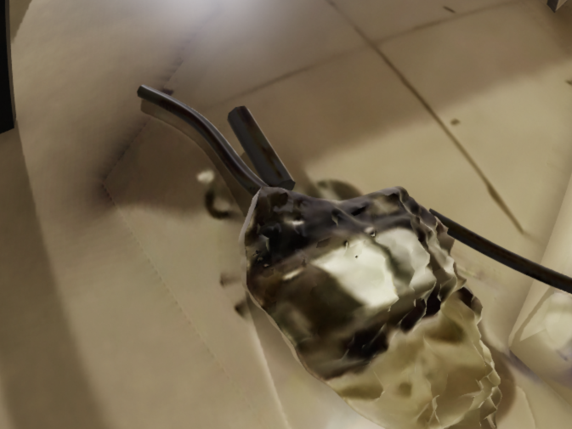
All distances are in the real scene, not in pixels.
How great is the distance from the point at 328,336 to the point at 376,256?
0.032m

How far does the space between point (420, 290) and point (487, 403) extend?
0.166 feet

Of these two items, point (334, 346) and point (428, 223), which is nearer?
point (334, 346)

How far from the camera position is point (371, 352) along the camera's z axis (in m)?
0.138

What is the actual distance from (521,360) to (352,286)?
113mm

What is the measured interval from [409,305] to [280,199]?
0.079m

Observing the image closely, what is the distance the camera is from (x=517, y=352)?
7.10 inches

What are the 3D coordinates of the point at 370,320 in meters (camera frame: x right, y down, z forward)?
(0.026, 0.033, 0.132)

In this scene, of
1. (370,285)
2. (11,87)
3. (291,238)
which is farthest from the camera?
(11,87)

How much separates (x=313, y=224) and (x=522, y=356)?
0.118 m

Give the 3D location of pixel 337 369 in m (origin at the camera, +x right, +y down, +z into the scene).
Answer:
(0.018, 0.054, 0.147)

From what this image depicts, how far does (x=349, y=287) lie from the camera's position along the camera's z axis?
0.137 meters

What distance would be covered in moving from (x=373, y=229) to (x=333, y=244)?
0.015 meters

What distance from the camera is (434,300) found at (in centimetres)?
13.9

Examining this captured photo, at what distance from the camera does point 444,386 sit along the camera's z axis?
12.5 cm

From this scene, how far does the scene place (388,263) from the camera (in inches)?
5.39

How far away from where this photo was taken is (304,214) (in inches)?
7.07

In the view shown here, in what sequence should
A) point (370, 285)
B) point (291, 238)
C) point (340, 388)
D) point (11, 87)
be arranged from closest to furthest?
point (370, 285) → point (340, 388) → point (291, 238) → point (11, 87)

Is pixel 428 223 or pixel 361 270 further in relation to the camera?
pixel 428 223

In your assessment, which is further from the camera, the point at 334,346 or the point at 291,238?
the point at 291,238

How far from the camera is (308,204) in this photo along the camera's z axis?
18.6 cm

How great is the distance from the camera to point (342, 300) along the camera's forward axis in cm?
13.7

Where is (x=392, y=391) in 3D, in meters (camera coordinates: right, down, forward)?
(0.035, 0.056, 0.131)
